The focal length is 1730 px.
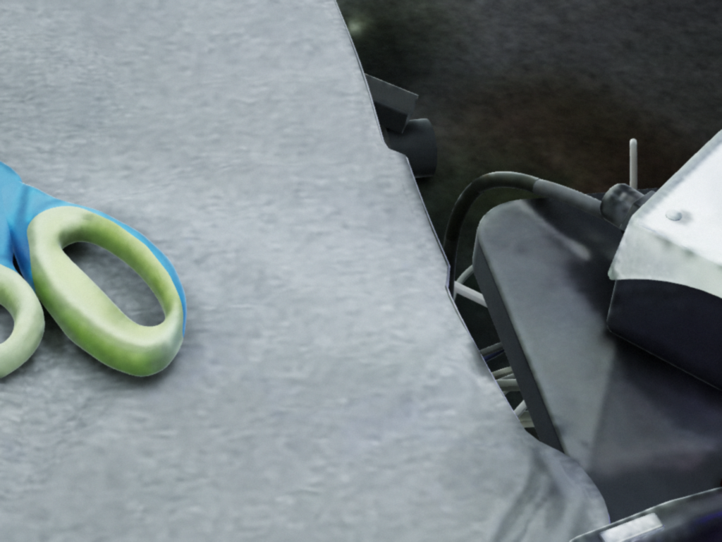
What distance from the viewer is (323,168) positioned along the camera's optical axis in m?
0.633

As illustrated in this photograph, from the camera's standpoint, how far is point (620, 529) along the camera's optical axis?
460mm

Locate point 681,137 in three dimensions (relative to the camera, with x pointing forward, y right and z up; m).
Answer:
(1.882, 0.348, 0.144)

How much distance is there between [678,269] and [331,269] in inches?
4.75

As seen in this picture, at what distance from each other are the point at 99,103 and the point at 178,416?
16.6 cm

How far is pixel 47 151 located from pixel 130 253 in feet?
0.265

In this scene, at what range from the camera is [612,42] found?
2.011m

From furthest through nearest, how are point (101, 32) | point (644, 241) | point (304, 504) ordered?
point (101, 32)
point (644, 241)
point (304, 504)

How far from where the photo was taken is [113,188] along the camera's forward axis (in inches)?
24.41

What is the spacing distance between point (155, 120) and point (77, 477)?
0.179 metres

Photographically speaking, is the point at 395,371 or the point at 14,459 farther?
the point at 395,371

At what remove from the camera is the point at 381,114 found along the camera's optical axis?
68.47 inches

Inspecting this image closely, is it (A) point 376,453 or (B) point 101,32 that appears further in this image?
(B) point 101,32

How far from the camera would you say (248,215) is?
611mm

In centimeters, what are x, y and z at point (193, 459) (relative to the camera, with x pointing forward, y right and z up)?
(52.6, -5.1, -5.7)

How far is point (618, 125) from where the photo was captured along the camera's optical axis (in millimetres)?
1890

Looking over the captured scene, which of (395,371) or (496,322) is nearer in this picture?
(395,371)

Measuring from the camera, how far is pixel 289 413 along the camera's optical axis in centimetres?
54.2

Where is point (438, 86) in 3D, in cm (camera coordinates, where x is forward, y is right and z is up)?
(192.0, 8.6, 20.4)

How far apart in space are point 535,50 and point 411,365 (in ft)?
4.811

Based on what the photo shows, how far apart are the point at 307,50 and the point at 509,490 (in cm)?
23.6

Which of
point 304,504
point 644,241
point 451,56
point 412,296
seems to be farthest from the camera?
point 451,56

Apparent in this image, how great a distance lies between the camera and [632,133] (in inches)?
74.06
